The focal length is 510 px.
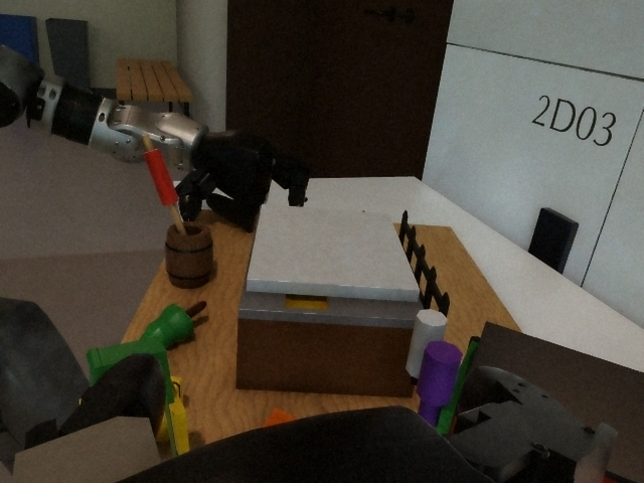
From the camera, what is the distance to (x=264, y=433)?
85 mm

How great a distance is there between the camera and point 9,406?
1.686ft

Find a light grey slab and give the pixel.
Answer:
[301, 242]

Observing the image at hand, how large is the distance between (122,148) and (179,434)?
16.74 inches

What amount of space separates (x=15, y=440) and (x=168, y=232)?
0.295m

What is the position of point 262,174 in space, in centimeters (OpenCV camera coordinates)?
(-6.8, -7.6, 58.4)

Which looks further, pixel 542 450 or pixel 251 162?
pixel 251 162

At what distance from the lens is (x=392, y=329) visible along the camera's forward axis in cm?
33.9

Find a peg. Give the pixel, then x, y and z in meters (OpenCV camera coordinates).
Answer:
[446, 365], at (0.048, 0.048, 0.197)

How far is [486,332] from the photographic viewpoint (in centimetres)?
21.7

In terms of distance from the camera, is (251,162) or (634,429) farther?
(251,162)

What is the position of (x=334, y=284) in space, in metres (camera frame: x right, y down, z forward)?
(0.009, 0.029, 0.348)

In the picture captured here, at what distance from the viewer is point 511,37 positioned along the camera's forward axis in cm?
68.6

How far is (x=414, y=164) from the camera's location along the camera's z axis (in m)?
1.837

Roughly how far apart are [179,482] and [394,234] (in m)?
0.373

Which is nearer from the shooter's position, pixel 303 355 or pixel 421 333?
pixel 421 333

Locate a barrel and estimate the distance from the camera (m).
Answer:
(188, 263), 0.454 m

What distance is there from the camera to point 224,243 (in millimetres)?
563

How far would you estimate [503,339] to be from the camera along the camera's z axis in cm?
21.4

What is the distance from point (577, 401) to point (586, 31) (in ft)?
1.711
